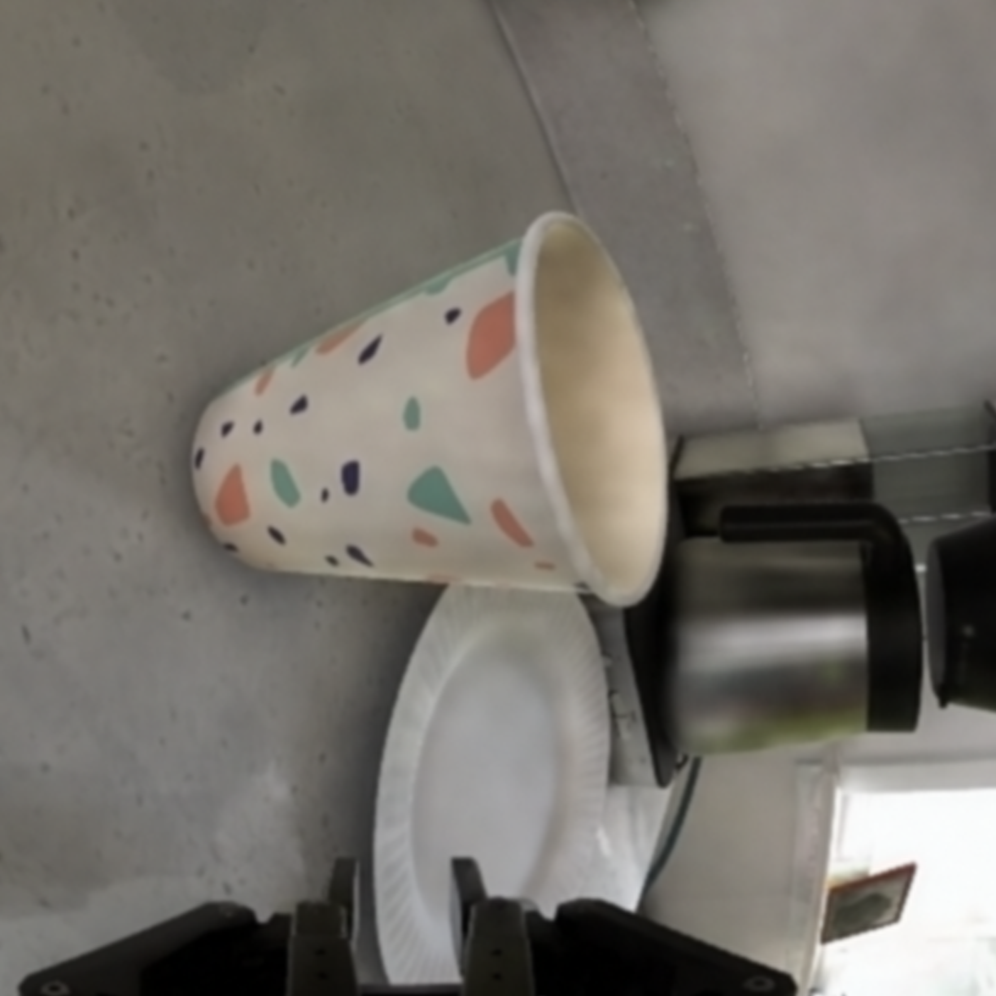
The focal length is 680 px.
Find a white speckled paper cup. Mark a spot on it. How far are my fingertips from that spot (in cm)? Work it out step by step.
Where the fingertips would meet: at (412, 889), depth ~ 17.7 cm
White speckled paper cup: at (528, 469), depth ~ 11.5 cm
Forward = object depth - fingertip depth = 11.5 - 17.7 = -6.2 cm
Right of the fingertips ~ 2.0 cm
Down from the fingertips ~ -11.1 cm
Total distance = sqrt(forward**2 + right**2 + down**2) = sqrt((-6.2)**2 + 2.0**2 + (-11.1)**2) = 12.9 cm
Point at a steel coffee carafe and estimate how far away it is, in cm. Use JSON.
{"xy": [809, 657], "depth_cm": 34.5}
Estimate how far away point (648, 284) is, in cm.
49.5
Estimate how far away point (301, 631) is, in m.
0.213
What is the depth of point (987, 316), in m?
0.377
